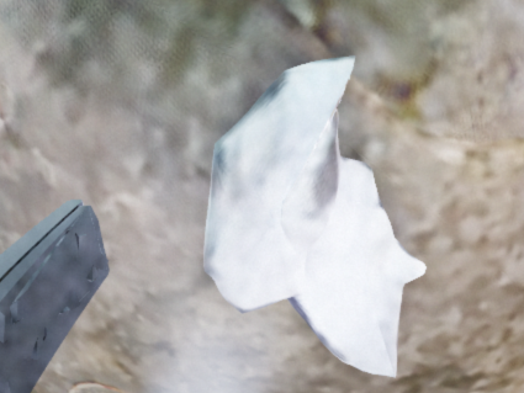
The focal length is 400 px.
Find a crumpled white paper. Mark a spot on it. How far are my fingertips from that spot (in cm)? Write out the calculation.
Where the fingertips would meet: at (326, 235), depth: about 6.8 cm
Crumpled white paper: at (274, 217), depth: about 11.2 cm
Ahead = object depth - fingertip depth = 11.2 - 6.8 = 4.4 cm
Right of the fingertips: about -1.3 cm
Down from the fingertips: about -0.1 cm
Total distance = sqrt(ahead^2 + right^2 + down^2) = sqrt(4.4^2 + (-1.3)^2 + (-0.1)^2) = 4.6 cm
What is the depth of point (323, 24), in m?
0.122
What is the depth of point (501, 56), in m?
0.127
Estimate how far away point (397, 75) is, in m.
0.130
